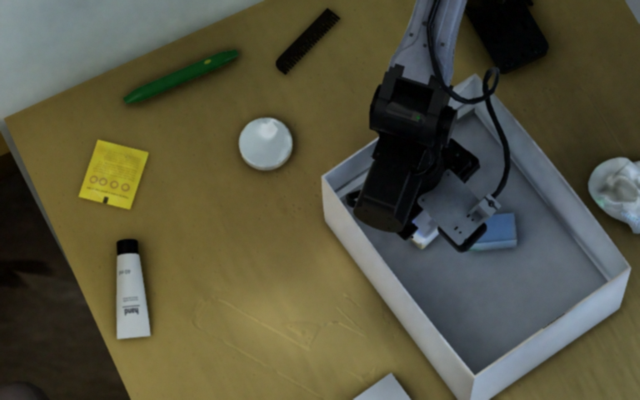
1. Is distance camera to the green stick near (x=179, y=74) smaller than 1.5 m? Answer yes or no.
No.
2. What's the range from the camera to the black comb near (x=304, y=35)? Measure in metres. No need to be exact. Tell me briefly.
Maybe 2.5 m.
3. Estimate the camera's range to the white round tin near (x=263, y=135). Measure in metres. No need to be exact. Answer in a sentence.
I'd say 2.5 m.
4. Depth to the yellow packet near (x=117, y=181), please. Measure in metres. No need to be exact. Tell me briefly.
Roughly 2.5 m.
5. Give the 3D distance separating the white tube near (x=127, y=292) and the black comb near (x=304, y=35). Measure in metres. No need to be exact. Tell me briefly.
About 0.4 m, straight-line.
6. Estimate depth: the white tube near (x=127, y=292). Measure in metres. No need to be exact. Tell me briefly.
2.4 m, roughly.
